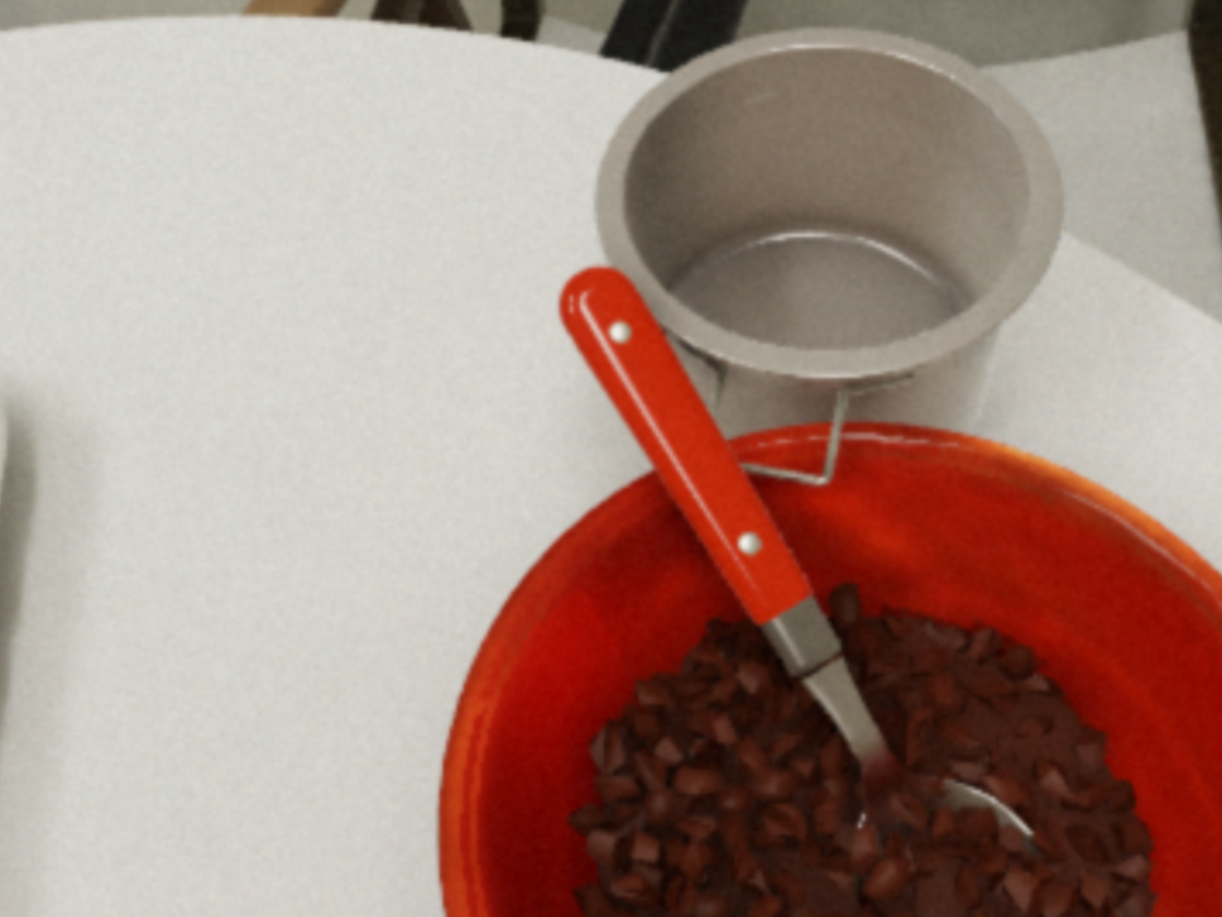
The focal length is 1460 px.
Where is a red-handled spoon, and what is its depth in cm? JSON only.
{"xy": [725, 530], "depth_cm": 29.9}
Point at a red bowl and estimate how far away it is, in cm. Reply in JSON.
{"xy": [993, 558], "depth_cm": 31.1}
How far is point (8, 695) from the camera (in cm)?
36.7
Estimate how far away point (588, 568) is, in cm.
30.6
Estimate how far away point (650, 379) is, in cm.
30.3
